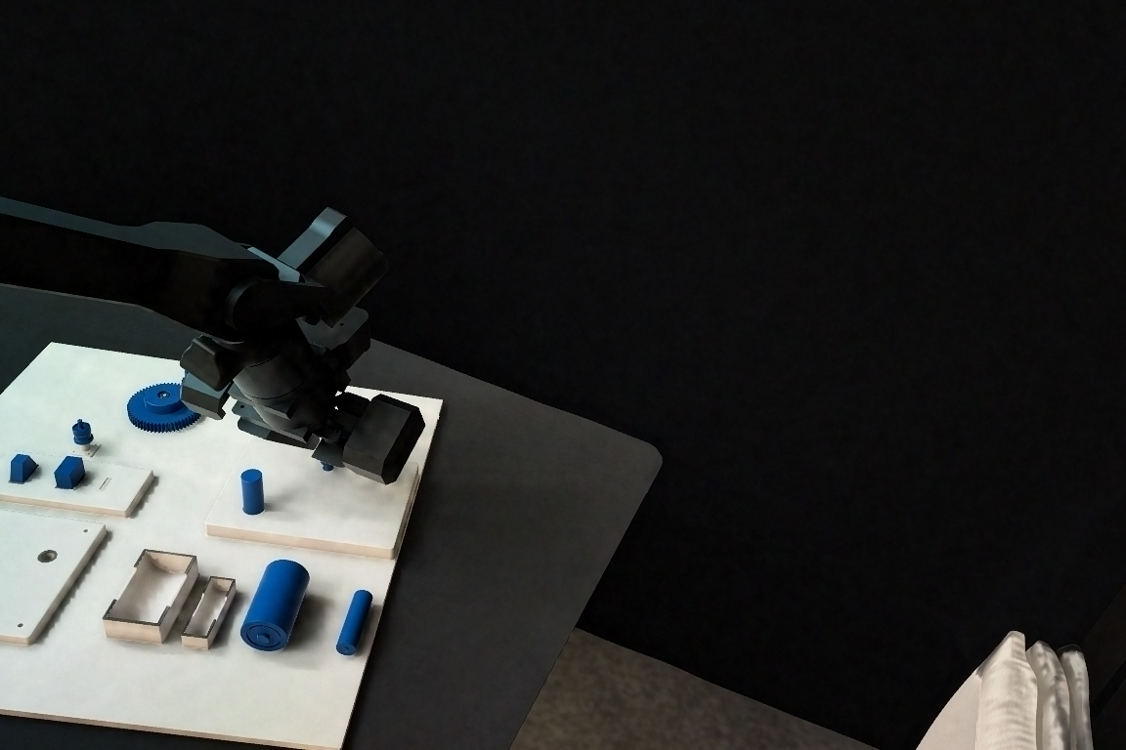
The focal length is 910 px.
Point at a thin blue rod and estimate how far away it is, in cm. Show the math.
Location: (357, 619)
Endpoints: (343, 655), (365, 590)
Size in the image = √((365 − 343)² + (655 − 590)²) = 69 px
Real size ≈ 5.1 cm
Distance from the camera = focal length × real size / size in the image = 910 × 5.1 / 69 = 67.3 cm
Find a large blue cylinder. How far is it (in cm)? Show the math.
Location: (266, 631)
Endpoints: (258, 649), (294, 561)
Size in the image = √((294 − 258)² + (649 − 561)²) = 95 px
Real size ≈ 6.6 cm
Distance from the camera = focal length × real size / size in the image = 910 × 6.6 / 95 = 63.2 cm
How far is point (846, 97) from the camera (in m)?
1.04
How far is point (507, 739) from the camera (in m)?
0.64
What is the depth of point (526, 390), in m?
1.50
